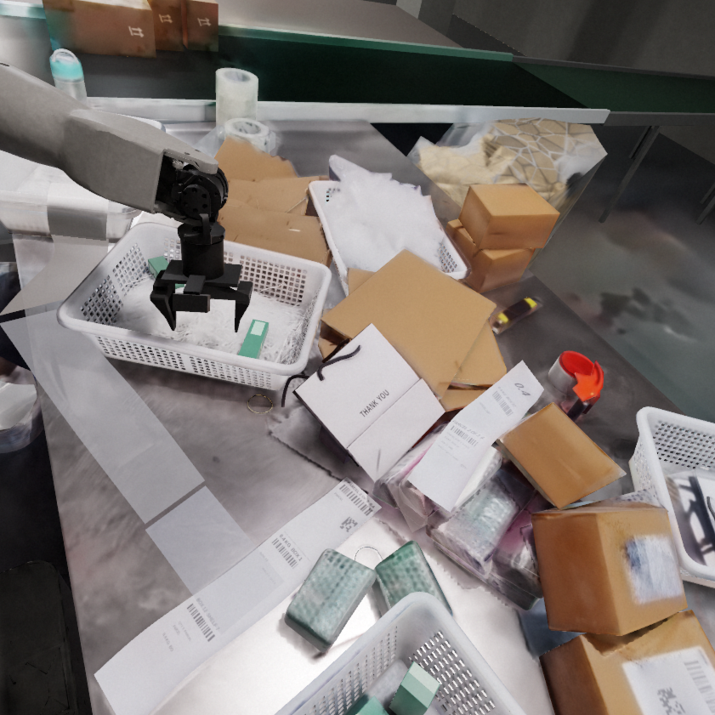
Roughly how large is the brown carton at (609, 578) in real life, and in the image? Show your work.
Real size ~ 18.9 cm
Edges: (594, 500), (621, 635)
Apparent size = sqrt((621 - 594)**2 + (635 - 500)**2) = 138 px
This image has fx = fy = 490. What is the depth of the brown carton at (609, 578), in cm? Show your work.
Depth = focal length * real size / apparent size = 490 * 18.9 / 138 = 67.1 cm
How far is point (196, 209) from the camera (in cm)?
64.1
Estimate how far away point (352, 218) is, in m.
1.193
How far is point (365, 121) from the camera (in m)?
1.924
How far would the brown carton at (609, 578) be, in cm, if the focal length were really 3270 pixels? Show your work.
Depth = focal length * real size / apparent size = 3270 * 18.9 / 138 = 447.8 cm
